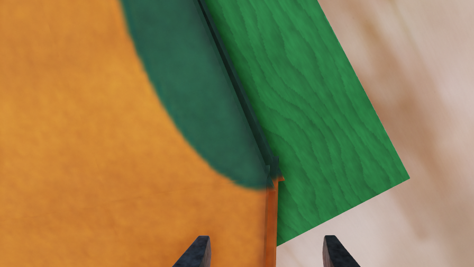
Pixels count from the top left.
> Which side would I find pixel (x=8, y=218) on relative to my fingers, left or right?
left
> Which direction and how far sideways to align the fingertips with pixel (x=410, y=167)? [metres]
0.095 metres right
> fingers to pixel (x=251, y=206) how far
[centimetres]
1.8 centimetres
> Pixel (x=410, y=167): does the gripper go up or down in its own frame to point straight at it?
down
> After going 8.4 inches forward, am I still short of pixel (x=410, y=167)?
no
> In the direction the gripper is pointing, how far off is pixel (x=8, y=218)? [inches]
0.5 inches
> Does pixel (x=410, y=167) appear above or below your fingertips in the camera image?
above
